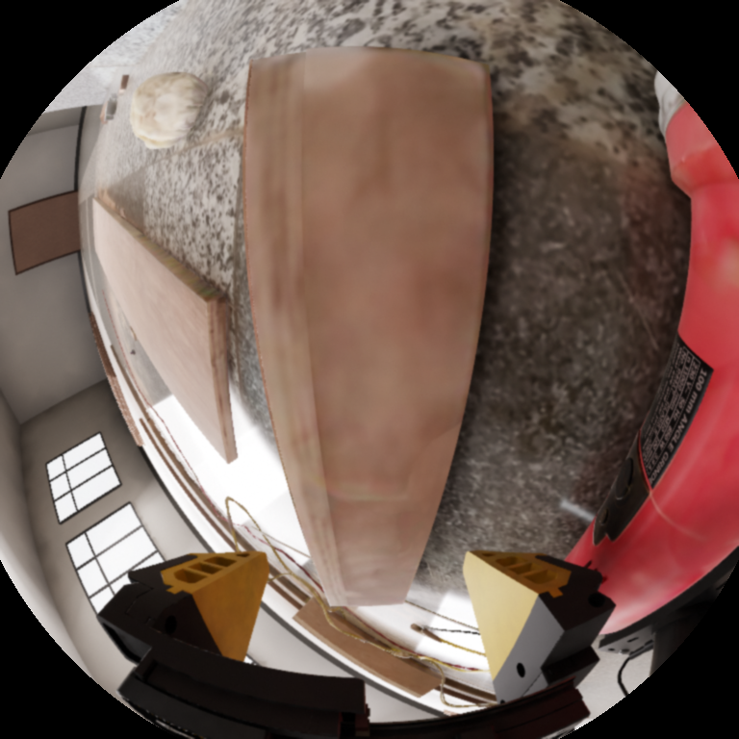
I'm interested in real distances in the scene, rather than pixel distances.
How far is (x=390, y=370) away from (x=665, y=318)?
11.9cm

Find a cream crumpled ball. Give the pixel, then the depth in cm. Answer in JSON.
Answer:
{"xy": [172, 113], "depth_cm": 13.6}

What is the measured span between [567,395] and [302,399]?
116 millimetres

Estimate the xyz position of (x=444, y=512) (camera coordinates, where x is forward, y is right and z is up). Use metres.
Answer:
(0.178, 0.052, -0.100)

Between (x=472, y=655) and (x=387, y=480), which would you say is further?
(x=472, y=655)

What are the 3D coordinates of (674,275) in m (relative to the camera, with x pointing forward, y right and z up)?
(0.061, 0.117, 0.036)

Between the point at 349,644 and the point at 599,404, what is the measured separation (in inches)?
30.62

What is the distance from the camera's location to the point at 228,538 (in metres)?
0.811

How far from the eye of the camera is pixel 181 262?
270mm

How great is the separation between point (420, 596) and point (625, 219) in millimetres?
370

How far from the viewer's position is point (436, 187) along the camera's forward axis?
3.14 inches

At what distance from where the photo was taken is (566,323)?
97 millimetres

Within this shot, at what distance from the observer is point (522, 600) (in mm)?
60

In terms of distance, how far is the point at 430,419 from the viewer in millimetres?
121

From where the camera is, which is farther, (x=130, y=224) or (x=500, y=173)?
(x=130, y=224)

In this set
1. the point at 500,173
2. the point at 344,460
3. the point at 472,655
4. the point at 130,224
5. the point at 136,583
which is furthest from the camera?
the point at 130,224

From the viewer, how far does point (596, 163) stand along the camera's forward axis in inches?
2.50

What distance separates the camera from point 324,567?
0.187 meters
